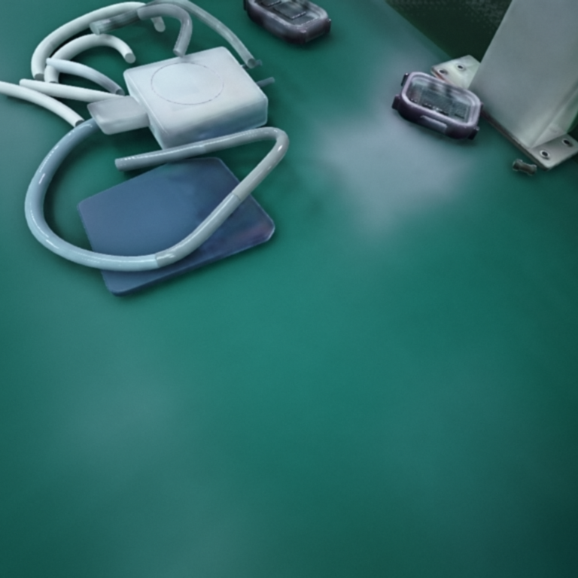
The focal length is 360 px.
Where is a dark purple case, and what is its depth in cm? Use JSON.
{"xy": [427, 101], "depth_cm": 20.4}
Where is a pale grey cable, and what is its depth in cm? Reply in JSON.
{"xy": [114, 114], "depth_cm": 15.4}
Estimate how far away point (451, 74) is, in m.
0.234
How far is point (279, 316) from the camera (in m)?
0.137
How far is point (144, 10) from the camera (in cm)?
19.0
